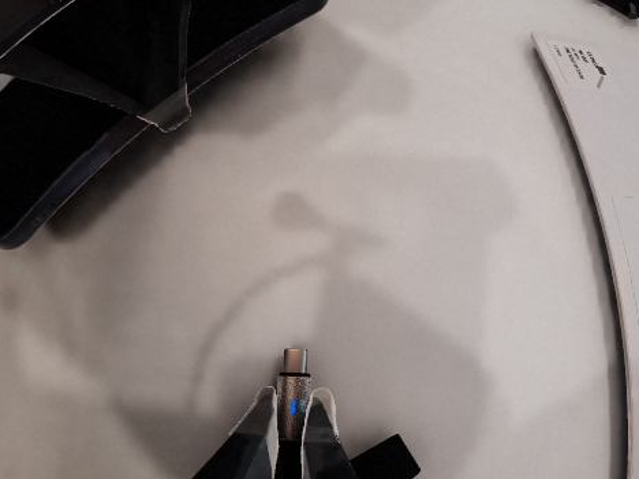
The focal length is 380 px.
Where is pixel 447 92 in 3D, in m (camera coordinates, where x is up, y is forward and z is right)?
(0.061, 0.145, 0.052)

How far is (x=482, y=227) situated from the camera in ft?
0.403

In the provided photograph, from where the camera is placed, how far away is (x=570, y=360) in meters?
0.104

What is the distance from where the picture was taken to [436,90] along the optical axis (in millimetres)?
145

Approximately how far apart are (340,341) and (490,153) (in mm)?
89

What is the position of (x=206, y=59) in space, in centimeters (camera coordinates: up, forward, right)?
(6.1, 11.5, -3.8)

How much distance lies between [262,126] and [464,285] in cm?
9.4

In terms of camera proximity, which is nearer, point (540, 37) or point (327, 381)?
point (327, 381)

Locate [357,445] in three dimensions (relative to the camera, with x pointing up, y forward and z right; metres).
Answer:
(-0.061, 0.101, 0.011)

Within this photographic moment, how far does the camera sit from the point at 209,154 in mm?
141

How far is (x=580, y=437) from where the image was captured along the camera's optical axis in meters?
0.094

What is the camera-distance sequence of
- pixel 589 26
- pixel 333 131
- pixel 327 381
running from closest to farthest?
pixel 327 381
pixel 333 131
pixel 589 26

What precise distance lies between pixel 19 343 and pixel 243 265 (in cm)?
10.3

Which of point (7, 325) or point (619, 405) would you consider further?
point (7, 325)

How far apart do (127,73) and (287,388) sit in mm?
98

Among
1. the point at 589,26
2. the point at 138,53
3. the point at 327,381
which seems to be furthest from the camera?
the point at 589,26

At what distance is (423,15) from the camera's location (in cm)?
16.4

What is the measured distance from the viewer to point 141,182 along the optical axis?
0.139 meters

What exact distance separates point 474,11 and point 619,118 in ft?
0.298

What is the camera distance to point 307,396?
9.9 cm

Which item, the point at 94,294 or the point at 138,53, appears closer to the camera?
the point at 138,53

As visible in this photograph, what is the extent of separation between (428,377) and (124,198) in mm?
127

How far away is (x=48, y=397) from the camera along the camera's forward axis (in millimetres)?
111
